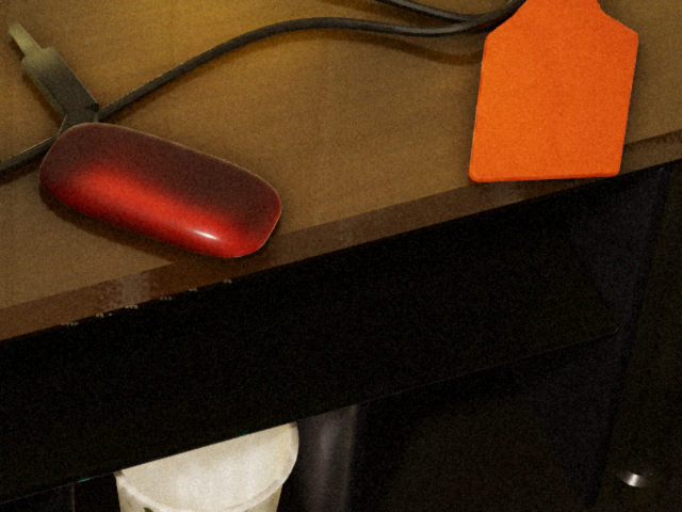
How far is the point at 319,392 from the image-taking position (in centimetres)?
108.2

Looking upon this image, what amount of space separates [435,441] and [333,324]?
0.486ft

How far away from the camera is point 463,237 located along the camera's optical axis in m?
1.141

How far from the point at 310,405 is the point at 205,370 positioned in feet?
0.147

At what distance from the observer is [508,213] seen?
1.151 metres

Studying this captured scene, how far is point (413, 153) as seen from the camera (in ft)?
3.332

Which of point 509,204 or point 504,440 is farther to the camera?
point 504,440

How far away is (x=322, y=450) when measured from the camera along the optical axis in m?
1.153

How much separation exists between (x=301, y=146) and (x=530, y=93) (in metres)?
0.090

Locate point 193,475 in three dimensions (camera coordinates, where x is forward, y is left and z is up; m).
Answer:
(1.162, 0.063, -0.093)

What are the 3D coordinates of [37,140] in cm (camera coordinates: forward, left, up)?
(100.8, 11.2, 4.3)

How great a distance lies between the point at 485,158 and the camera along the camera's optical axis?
3.307 feet

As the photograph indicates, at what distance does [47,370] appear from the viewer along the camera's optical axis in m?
1.080

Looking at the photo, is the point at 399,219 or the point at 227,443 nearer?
the point at 399,219

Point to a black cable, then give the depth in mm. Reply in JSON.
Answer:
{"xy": [421, 9], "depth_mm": 1060}

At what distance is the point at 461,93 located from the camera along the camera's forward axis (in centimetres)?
103.8

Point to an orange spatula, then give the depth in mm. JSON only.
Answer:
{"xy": [554, 100], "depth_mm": 1028}

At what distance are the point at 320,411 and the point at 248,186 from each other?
0.131 m

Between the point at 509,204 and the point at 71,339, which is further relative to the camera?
the point at 71,339
